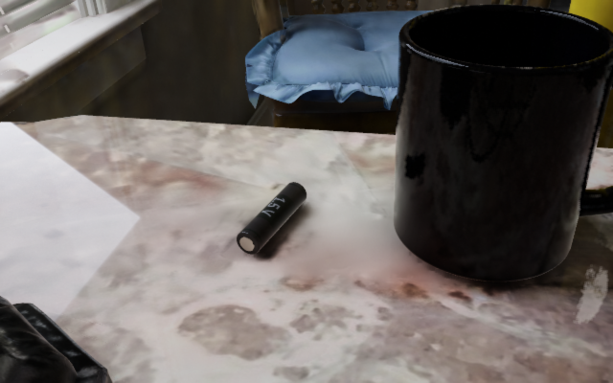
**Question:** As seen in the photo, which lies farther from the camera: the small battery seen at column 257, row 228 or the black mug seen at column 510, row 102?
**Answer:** the small battery

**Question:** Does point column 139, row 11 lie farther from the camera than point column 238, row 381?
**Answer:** yes

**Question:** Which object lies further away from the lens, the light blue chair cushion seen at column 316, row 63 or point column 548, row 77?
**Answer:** the light blue chair cushion seen at column 316, row 63

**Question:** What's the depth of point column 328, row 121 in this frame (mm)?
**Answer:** 771 millimeters

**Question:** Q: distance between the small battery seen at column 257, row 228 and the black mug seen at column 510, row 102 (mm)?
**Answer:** 124 millimeters

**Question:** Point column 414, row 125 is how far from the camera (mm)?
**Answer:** 234 millimeters

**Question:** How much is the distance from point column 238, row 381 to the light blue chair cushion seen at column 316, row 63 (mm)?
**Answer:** 596 millimeters

